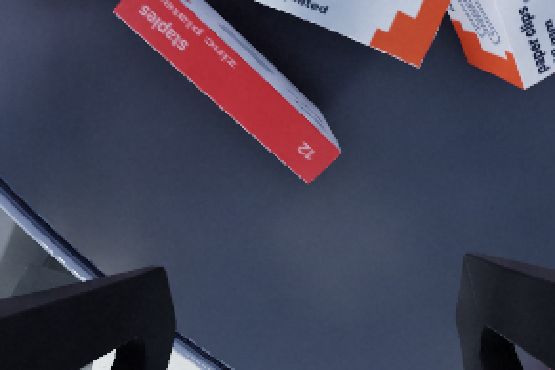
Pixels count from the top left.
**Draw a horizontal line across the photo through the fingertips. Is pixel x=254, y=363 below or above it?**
Below.

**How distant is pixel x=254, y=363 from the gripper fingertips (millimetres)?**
Around 139 mm.

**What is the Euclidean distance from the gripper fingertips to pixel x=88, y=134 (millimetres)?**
Around 106 mm.

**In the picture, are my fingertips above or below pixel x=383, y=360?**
Above.

